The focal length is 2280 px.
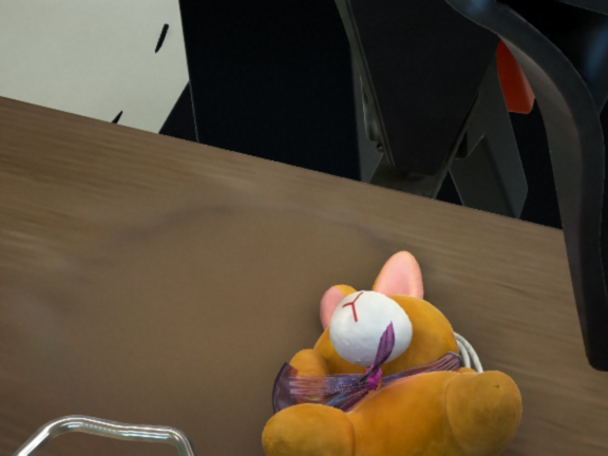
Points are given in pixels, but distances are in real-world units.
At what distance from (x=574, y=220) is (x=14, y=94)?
59.92 inches

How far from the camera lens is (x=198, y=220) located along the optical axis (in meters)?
0.607

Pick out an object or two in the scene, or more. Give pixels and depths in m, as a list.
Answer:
- silver pot (175,434): 0.348 m

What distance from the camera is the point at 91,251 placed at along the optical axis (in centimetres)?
60.0

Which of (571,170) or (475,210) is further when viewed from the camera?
(475,210)

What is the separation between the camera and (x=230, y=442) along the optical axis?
1.771 ft

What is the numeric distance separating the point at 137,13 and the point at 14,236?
4.523ft

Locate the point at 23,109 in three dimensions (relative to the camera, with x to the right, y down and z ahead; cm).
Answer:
(-8.0, -3.4, 65.3)

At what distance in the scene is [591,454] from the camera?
0.528m

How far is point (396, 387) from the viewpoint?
1.682ft

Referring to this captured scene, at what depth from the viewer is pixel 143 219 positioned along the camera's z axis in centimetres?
60.9

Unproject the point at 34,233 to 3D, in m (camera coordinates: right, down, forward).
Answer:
(-0.072, 0.002, 0.608)

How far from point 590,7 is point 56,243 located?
0.921ft

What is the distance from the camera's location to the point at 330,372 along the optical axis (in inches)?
20.87

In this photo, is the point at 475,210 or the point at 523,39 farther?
the point at 475,210

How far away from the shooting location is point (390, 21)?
46.4 centimetres

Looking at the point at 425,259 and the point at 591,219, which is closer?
the point at 591,219

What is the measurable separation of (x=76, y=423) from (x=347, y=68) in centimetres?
58.1
